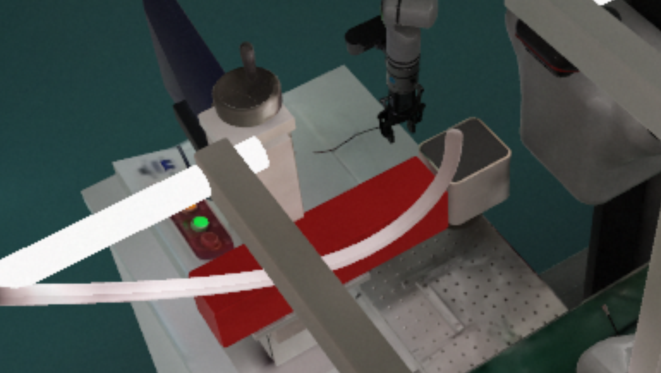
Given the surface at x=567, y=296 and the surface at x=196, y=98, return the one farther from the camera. The surface at x=567, y=296
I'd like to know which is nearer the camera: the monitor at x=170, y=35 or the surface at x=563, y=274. The monitor at x=170, y=35
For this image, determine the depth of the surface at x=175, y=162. 2.27 metres
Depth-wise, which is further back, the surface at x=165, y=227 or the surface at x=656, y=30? The surface at x=165, y=227
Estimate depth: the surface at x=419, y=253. 2.11 metres
